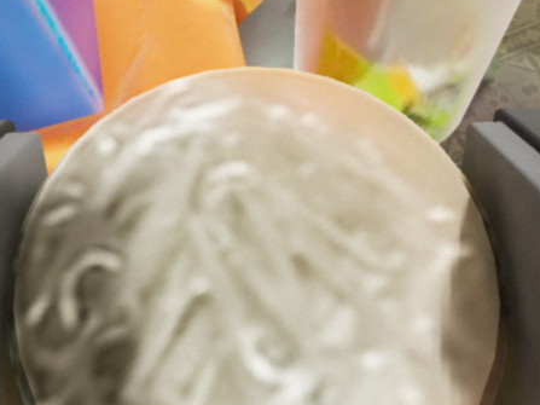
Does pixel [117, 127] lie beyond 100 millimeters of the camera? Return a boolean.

False

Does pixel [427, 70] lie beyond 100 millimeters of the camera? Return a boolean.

True

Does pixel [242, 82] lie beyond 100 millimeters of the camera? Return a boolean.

False

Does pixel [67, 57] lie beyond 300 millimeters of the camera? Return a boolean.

False

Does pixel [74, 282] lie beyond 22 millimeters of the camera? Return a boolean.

True

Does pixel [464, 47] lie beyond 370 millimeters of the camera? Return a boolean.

False

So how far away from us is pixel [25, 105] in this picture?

176 millimeters.

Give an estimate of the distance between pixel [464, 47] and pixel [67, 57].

115 millimeters.

